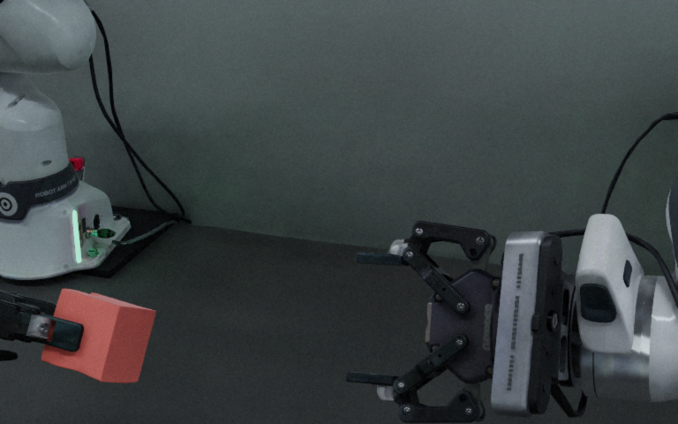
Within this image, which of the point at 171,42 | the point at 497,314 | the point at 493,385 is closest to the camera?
the point at 493,385

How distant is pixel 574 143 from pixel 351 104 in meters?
0.312

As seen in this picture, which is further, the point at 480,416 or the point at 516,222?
the point at 516,222

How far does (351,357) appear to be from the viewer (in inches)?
52.38

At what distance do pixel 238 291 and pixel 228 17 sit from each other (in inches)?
15.33

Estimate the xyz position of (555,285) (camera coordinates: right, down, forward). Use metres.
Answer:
(0.142, 0.048, 0.729)

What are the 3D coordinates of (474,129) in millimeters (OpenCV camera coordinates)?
(183, -112, 1502)

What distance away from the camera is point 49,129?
1.486 m

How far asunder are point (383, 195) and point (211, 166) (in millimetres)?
275

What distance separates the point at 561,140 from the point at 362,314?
0.348m

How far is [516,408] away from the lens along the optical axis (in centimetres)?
71.3

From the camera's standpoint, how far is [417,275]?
1524 mm

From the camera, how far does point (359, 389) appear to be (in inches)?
49.75

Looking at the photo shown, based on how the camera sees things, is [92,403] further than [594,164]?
No

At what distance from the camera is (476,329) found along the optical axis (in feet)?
2.654

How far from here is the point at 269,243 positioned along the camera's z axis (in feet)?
5.372

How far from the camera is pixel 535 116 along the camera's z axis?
4.801 feet
